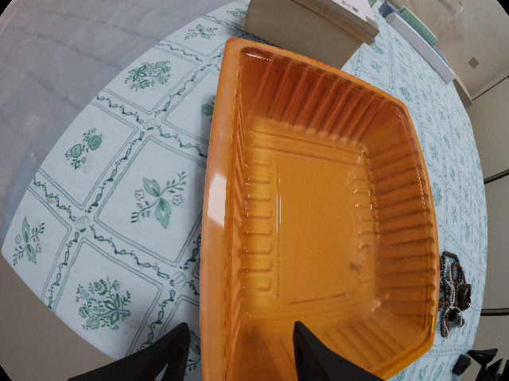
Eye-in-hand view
What direction, left or right, puts the gripper in line with the brown watch seen at x=460, y=296?
(A) left
(B) right
(B)
How do I reposition the tool tip sideways and up or down so it's aimed at the book seen at x=341, y=23?
(A) right by 10.9 centimeters / down by 25.3 centimeters
(B) left by 10.9 centimeters / up by 25.3 centimeters
(C) left by 10.9 centimeters / down by 25.3 centimeters
(D) right by 10.9 centimeters / up by 25.3 centimeters
(D)
up/down in my cam frame to face the brown watch seen at x=460, y=296
(A) up
(B) down
(B)
Are the jaws nearer the spot at pixel x=333, y=141 or the spot at pixel x=234, y=307?
(A) the spot at pixel x=234, y=307
(B) the spot at pixel x=333, y=141
(A)
distance camera the book seen at x=341, y=23
(A) 17.8 centimeters
(B) 25.9 centimeters
(A)
